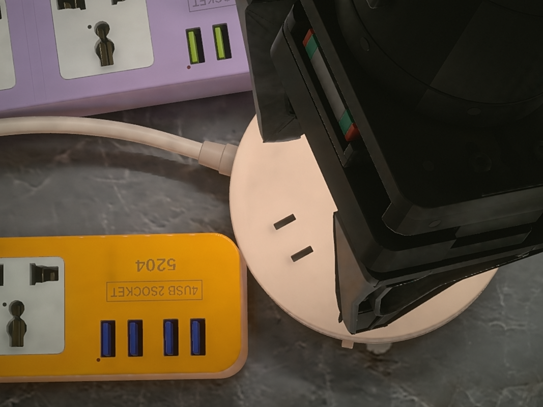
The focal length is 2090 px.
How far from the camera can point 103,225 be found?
0.761m

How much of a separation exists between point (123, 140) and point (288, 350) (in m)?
0.098

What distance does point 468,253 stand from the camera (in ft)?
1.720

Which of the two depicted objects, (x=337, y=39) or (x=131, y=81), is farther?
(x=131, y=81)

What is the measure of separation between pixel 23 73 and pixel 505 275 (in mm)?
187

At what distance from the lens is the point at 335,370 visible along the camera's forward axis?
29.51 inches

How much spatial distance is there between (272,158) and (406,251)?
0.227 m

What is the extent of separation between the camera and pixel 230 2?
73.8 centimetres

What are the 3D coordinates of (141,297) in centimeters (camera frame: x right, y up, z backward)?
(-4.5, -3.3, -72.5)

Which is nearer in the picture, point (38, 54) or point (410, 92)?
point (410, 92)

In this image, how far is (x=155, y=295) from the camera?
0.725 metres

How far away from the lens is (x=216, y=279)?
28.53 inches

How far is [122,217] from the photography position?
2.498ft

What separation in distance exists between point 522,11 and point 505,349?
29.5cm

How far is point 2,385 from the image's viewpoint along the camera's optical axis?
75.5 centimetres

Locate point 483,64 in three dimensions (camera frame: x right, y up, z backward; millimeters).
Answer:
(49, 32, -487)

